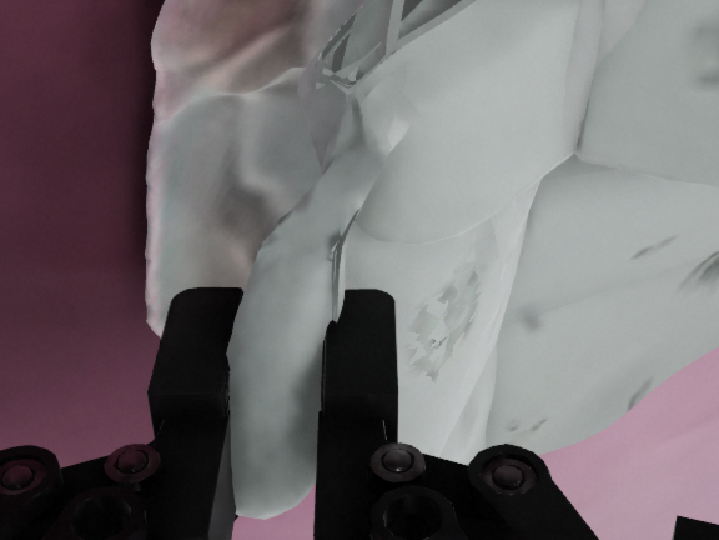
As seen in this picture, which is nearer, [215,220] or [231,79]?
[231,79]

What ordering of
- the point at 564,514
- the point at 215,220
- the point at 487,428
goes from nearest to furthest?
the point at 564,514
the point at 215,220
the point at 487,428

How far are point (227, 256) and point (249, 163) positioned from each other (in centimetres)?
2.6

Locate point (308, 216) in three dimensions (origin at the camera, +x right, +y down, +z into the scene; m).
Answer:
(-0.005, -0.006, 0.117)

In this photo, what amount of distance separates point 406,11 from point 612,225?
6.9 cm

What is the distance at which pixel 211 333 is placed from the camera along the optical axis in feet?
0.385

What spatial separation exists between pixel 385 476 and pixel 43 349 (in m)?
0.171

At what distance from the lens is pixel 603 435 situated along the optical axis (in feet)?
1.533

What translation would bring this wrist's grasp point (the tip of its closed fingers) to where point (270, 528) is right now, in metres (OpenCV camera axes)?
(-0.024, 0.083, 0.268)

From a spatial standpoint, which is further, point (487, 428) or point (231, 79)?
point (487, 428)

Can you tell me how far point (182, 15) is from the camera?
0.156 meters

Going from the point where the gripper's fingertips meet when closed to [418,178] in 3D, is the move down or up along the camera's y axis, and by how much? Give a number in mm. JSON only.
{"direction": "up", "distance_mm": 19}

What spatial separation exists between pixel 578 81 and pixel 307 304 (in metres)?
0.047

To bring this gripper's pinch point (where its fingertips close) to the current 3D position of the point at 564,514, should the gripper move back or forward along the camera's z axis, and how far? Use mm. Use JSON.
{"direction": "back", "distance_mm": 33}

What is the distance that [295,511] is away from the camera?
0.394 metres

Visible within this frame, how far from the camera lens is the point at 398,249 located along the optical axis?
13.8 cm

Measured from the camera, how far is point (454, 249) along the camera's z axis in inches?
5.84

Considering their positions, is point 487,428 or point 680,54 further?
point 487,428

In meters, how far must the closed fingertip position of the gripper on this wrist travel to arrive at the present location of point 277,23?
0.061

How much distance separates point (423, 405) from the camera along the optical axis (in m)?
0.167

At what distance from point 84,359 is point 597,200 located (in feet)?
0.452

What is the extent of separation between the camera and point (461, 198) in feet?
0.425

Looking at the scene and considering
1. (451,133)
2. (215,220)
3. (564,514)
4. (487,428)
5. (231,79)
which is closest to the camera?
(564,514)

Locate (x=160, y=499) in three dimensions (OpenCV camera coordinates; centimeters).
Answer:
(-1.8, 2.1, 10.2)

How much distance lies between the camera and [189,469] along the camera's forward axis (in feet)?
0.346

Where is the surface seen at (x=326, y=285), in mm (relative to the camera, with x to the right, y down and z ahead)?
(-3, 2, 117)

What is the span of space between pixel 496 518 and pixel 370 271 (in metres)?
0.046
